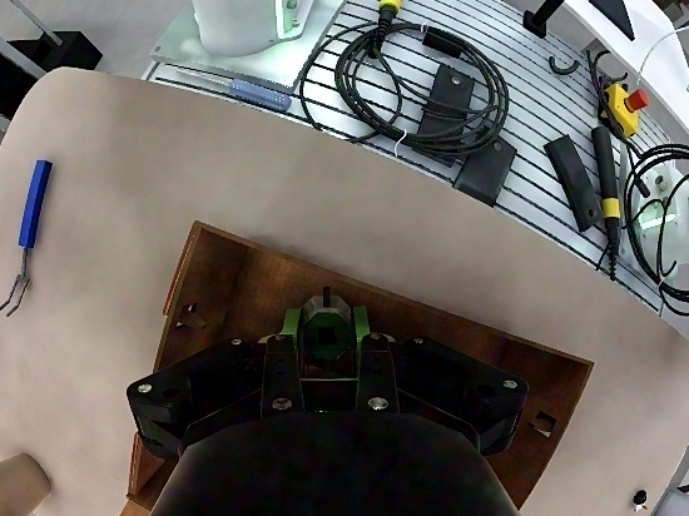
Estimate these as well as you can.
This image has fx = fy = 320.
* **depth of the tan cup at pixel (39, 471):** 7 inches
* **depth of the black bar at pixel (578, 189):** 16 inches
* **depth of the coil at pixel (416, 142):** 15 inches
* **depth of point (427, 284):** 9 inches
